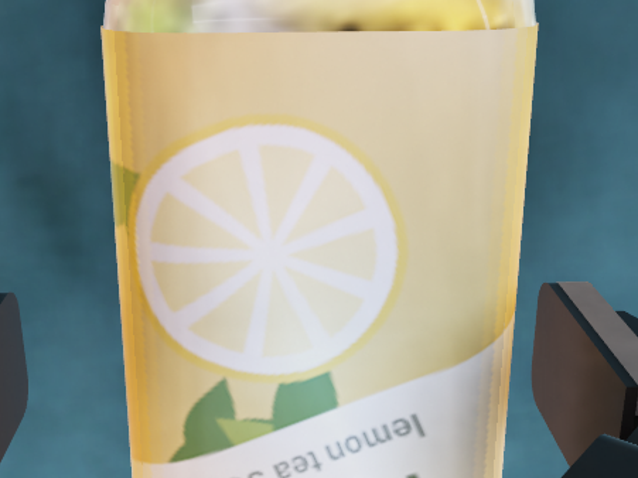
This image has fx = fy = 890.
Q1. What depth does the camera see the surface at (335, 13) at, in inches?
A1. Depth: 4 inches.

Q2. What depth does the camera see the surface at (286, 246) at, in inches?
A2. Depth: 5 inches.

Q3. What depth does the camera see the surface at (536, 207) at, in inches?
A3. Depth: 7 inches.

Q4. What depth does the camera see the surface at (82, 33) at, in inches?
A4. Depth: 7 inches.

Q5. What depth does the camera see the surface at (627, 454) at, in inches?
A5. Depth: 3 inches.

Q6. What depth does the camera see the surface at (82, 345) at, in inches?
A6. Depth: 7 inches.

